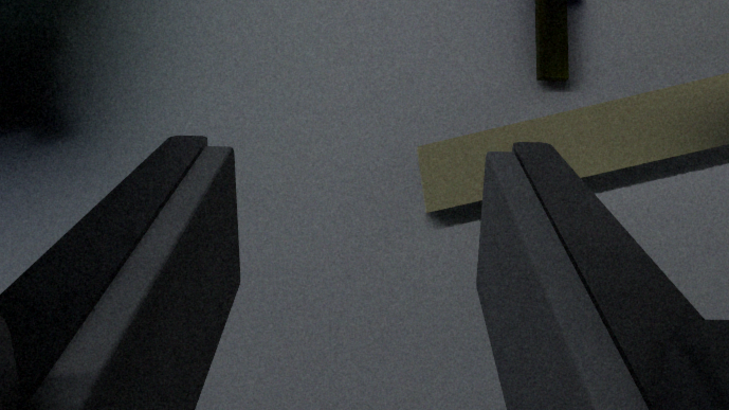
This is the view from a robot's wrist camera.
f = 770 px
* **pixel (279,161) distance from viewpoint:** 0.242 m.
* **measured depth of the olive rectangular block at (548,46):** 0.234 m.
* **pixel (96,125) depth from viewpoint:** 0.245 m.
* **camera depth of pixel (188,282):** 0.067 m.
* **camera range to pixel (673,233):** 0.237 m.
